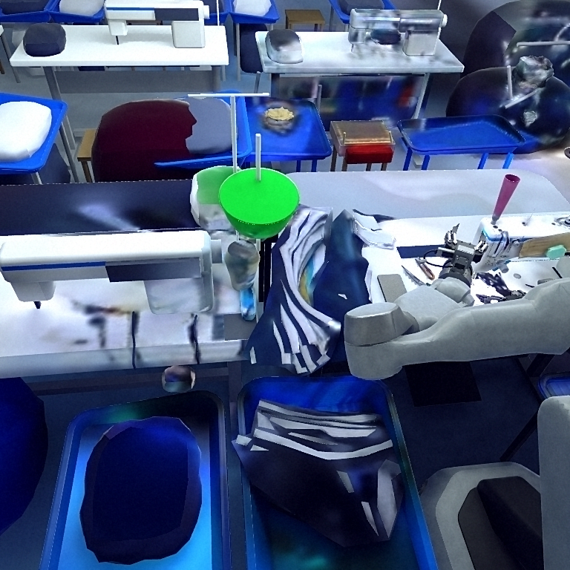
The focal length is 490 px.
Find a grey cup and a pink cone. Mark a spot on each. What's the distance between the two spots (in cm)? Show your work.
Grey cup: at (243, 270), depth ~ 136.9 cm
Pink cone: at (505, 196), depth ~ 130.2 cm
Gap across the image ~ 73.3 cm
Depth gap = 136.9 - 130.2 = 6.7 cm
Straight-line distance = sqrt(gap across the image**2 + depth gap**2) = sqrt(73.3**2 + 6.7**2) = 73.6 cm
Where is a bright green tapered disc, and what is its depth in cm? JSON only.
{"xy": [266, 209], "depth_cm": 135.1}
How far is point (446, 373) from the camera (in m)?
2.02
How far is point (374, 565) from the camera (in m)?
1.16
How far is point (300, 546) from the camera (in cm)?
118.2
